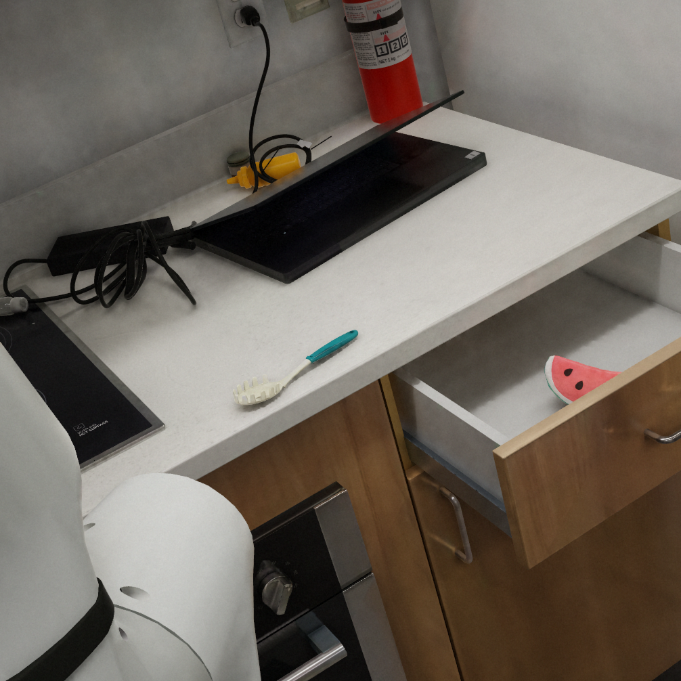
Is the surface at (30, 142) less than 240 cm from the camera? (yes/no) yes
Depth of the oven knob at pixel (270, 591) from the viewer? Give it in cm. 132
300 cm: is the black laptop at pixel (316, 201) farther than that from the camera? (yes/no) no
